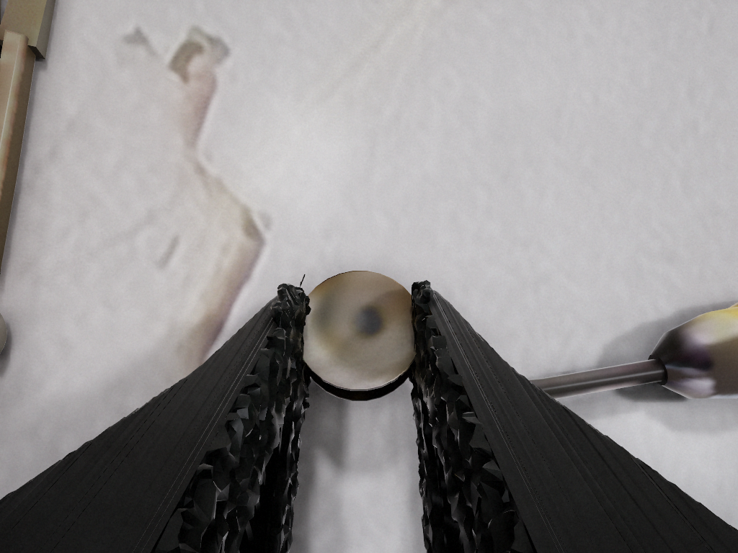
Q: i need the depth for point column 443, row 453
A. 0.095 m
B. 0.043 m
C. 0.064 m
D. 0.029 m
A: C.
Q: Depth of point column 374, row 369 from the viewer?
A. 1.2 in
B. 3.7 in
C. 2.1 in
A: B.
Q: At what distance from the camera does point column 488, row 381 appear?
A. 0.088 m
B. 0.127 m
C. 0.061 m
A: C.
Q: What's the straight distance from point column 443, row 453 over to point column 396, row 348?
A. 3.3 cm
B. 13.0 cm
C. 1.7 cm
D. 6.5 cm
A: A.
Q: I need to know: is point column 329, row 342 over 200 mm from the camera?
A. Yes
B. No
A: B.
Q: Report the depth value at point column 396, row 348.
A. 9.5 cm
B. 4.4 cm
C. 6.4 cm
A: A.
